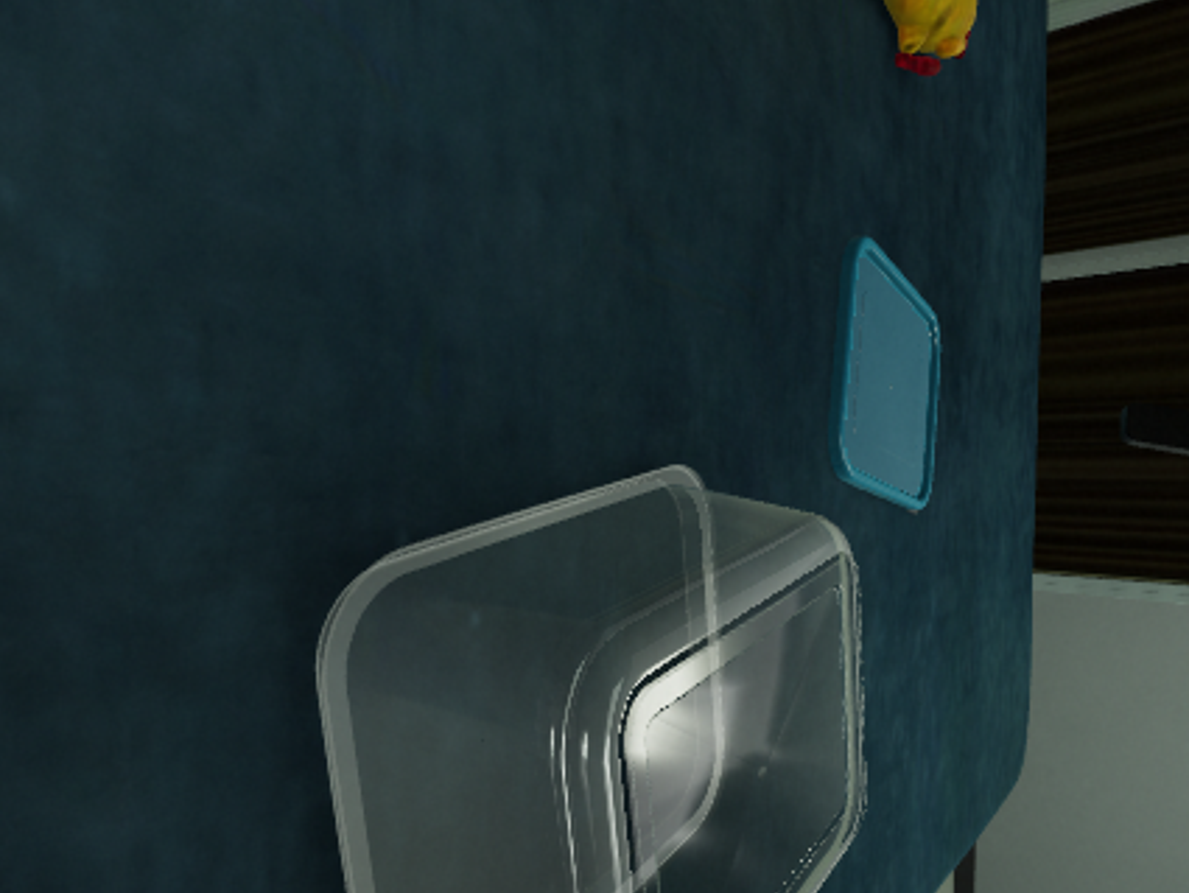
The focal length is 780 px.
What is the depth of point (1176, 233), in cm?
105.6
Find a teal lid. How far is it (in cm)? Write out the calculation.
Location: (879, 412)
Endpoints: (877, 494), (892, 263)
Span in the image = √((892 - 877)² + (494 - 263)²) = 231 px
Physical span ≈ 11.2 cm
Distance from the camera = focal length · physical span / span in the image = 780 · 11.2 / 231 = 37.8 cm
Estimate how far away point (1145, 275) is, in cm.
108.5
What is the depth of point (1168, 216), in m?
1.03
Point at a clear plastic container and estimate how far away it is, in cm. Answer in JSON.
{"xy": [720, 673], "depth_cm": 14.9}
